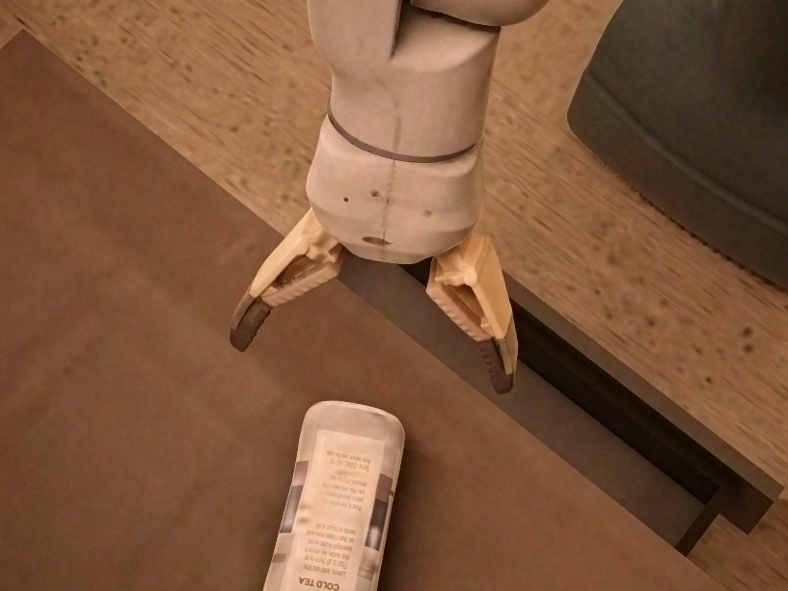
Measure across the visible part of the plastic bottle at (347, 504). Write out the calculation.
Actual size ≈ 5.9 cm
Edges: (289, 493), (390, 512)
Apparent size = √((390 - 289)² + (512 - 493)²) = 103 px
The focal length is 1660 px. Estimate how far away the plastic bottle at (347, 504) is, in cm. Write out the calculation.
Distance from the camera = focal length × actual size / apparent size = 1660 × 5.9 / 103 = 95.1 cm
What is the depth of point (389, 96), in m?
0.814
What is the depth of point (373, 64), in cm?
80.4
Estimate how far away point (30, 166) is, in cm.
108.6
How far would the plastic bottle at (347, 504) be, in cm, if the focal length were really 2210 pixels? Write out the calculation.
Distance from the camera = focal length × actual size / apparent size = 2210 × 5.9 / 103 = 126.6 cm
